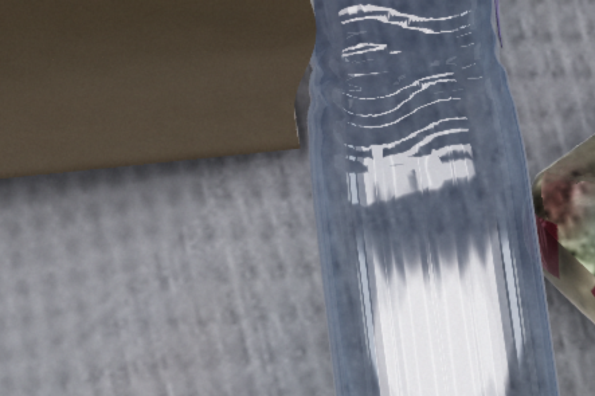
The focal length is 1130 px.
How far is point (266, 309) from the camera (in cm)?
31.4
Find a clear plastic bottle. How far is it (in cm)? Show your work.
Pixel: (404, 302)
Edges: (321, 273), (539, 246)
Apparent size = sqrt((539 - 321)**2 + (273 - 246)**2) = 220 px
Actual size ~ 5.3 cm
Distance from the camera = focal length * actual size / apparent size = 1130 * 5.3 / 220 = 27.2 cm
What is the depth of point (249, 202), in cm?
31.7
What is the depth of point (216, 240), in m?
0.315
